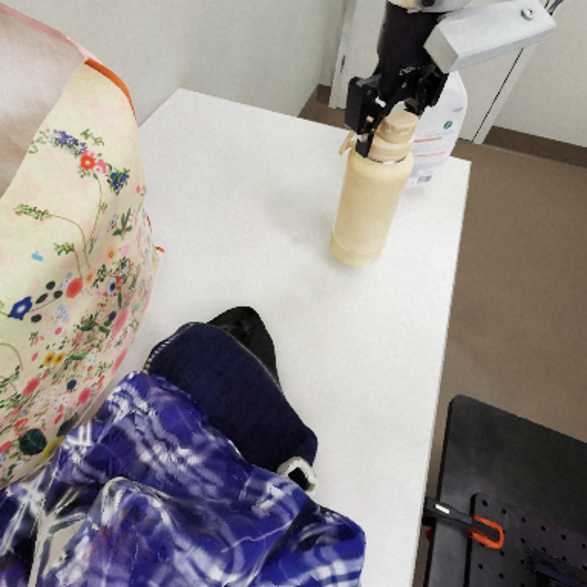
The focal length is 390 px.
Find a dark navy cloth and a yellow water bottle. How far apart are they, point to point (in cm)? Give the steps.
Dark navy cloth: pixel (204, 357), depth ~ 48.1 cm
Yellow water bottle: pixel (359, 227), depth ~ 60.2 cm
Offset in the image plane ~ 28.0 cm
Depth offset = 60.2 - 48.1 = 12.1 cm
Straight-line distance = sqrt(offset in the image plane**2 + depth offset**2) = sqrt(28.0**2 + 12.1**2) = 30.5 cm
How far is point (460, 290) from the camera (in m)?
1.828
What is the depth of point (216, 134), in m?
0.933
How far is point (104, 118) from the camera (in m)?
0.369
